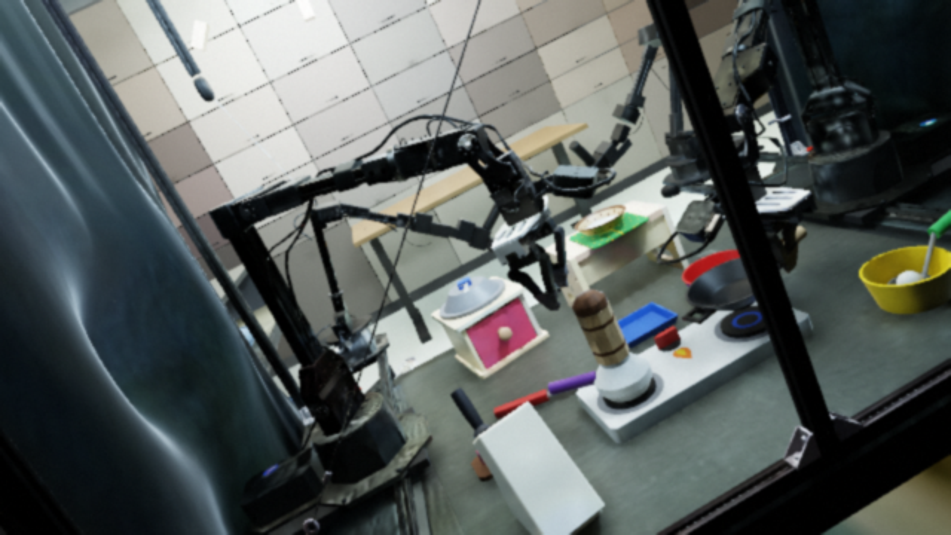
### Tell me if the wooden octagonal cylinder would slide into a 0.8 in opening without touching the sides. Yes or no?
No

### I want to know how far the lid is from the camera.
44.3 in

### Please determine how far apart the lid at pixel <470, 289> and the white slotted block at pixel <553, 474> are.
20.1 in

